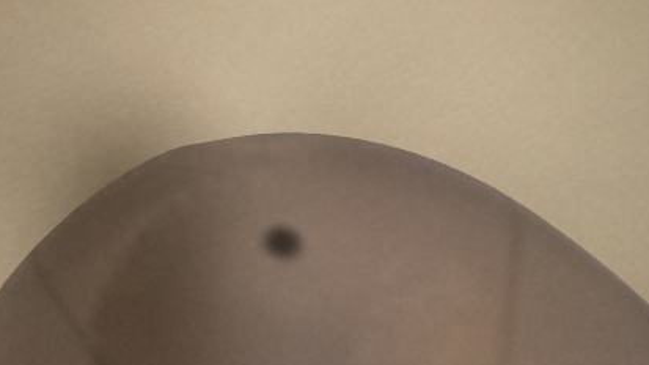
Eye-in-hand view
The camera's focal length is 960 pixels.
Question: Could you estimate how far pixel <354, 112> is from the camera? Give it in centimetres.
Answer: 24.4 centimetres

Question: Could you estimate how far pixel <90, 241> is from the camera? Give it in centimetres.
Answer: 13.1 centimetres

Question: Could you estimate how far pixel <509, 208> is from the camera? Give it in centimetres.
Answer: 13.3 centimetres

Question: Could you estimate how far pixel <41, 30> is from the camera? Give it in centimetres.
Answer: 25.7 centimetres

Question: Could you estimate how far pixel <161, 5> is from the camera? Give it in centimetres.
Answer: 25.8 centimetres

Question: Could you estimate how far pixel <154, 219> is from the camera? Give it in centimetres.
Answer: 13.1 centimetres

